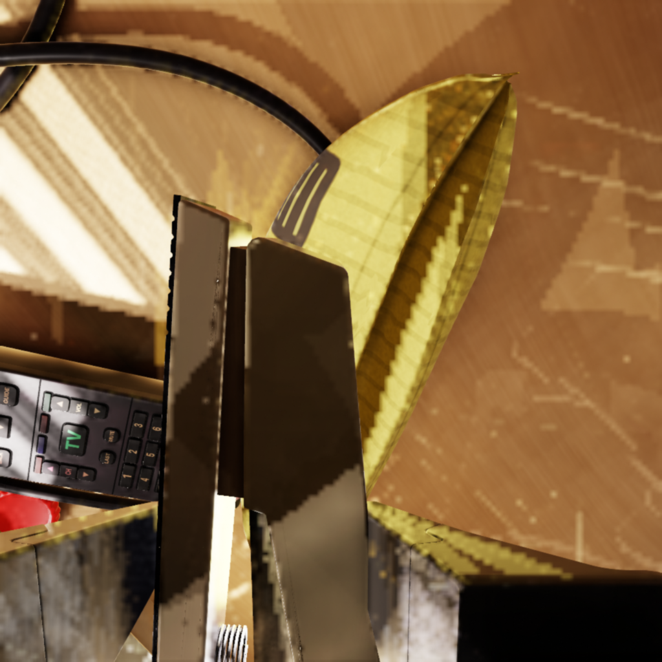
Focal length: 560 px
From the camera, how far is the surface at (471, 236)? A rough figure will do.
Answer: Around 18 centimetres.
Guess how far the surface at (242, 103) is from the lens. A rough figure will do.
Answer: Around 20 centimetres.
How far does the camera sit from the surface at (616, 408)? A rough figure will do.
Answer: Around 28 centimetres.
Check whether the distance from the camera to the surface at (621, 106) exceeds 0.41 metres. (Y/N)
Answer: N.
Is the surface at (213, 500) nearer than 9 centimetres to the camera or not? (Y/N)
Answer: N.
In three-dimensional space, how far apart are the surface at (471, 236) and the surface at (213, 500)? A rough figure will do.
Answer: Around 11 centimetres.
